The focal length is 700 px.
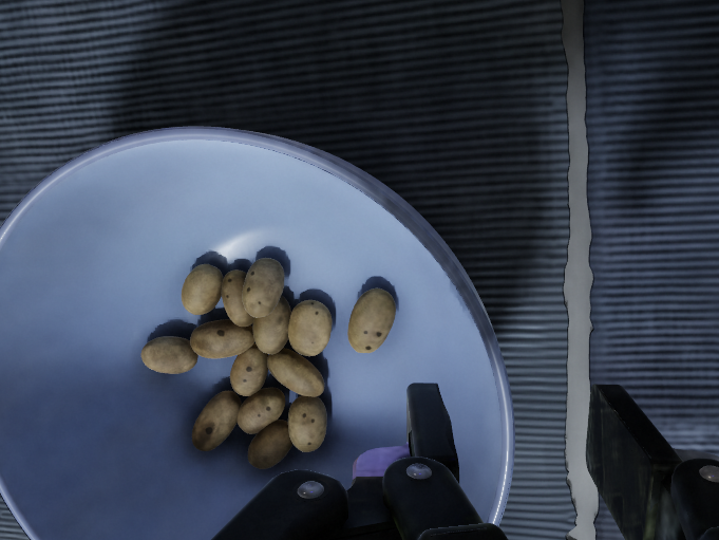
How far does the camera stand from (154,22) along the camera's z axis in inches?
9.18

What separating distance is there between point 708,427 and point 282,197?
0.509 feet

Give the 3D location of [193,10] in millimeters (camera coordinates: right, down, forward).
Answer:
(-55, -85, 229)

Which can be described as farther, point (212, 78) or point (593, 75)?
point (212, 78)

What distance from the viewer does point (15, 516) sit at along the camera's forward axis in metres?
0.203

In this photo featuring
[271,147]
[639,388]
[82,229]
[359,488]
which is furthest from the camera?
[639,388]

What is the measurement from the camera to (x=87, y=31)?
0.783 feet

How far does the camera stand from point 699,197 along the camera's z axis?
0.695ft

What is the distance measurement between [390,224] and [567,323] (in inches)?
2.74

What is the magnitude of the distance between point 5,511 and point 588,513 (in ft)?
0.790

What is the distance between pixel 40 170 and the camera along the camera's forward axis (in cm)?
25.6

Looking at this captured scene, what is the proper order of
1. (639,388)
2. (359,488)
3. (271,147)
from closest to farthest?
(359,488) < (271,147) < (639,388)

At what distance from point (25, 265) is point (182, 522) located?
0.329ft

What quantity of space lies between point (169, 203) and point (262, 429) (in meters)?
0.086

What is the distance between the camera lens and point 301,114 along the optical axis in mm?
231

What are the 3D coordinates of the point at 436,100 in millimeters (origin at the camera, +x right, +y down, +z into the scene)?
(24, -53, 221)

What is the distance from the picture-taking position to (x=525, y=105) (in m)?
0.215

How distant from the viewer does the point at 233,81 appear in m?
0.233

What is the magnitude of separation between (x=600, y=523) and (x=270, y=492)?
0.564ft

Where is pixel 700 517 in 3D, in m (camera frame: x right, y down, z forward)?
(0.051, 0.037, 0.107)

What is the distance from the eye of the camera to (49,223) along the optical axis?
0.632 ft

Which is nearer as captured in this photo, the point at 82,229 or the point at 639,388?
the point at 82,229

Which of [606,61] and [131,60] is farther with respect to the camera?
[131,60]
